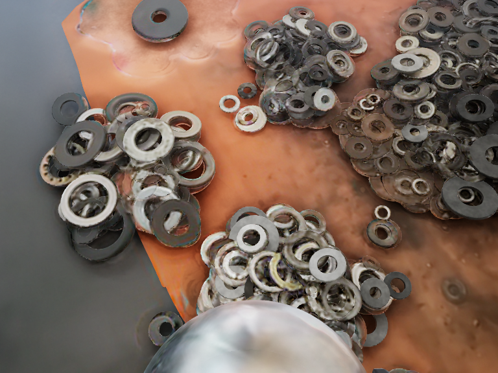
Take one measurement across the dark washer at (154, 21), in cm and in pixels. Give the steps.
True size ≈ 3.5 cm
Edge pixels: (131, 21), (188, 21)
Size in pixels = 188 - 131 = 57 px
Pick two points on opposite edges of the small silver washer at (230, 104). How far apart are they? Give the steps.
True size ≈ 1.1 cm
Edge pixels: (219, 104), (239, 104)
Size in pixels = 239 - 219 = 20 px
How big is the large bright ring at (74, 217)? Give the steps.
True size ≈ 2.7 cm
Edge pixels: (64, 216), (114, 184)
Size in pixels = sqrt((114 - 64)^2 + (216 - 184)^2) = 59 px
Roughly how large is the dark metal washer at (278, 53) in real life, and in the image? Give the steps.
True size ≈ 2.2 cm
Edge pixels: (254, 53), (294, 53)
Size in pixels = 294 - 254 = 40 px
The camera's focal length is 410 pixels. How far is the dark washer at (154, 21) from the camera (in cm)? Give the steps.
Distance from the camera = focal length * true size / size in pixels = 410 * 3.5 / 57 = 25.2 cm
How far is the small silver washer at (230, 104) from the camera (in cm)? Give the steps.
Distance from the camera = focal length * true size / size in pixels = 410 * 1.1 / 20 = 22.6 cm
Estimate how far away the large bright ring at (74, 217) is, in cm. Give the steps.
Distance from the camera = focal length * true size / size in pixels = 410 * 2.7 / 59 = 18.8 cm
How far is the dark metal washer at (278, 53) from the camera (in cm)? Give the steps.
Distance from the camera = focal length * true size / size in pixels = 410 * 2.2 / 40 = 22.6 cm
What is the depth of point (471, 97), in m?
0.214
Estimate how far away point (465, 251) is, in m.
0.195
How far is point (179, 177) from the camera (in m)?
0.198
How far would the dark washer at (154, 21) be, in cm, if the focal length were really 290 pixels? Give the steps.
Distance from the camera = focal length * true size / size in pixels = 290 * 3.5 / 57 = 17.8 cm
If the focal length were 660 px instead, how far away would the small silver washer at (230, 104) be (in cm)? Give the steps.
Distance from the camera = focal length * true size / size in pixels = 660 * 1.1 / 20 = 36.3 cm
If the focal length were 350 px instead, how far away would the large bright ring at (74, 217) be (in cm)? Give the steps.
Distance from the camera = focal length * true size / size in pixels = 350 * 2.7 / 59 = 16.0 cm
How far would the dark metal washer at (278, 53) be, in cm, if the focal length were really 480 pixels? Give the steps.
Distance from the camera = focal length * true size / size in pixels = 480 * 2.2 / 40 = 26.4 cm
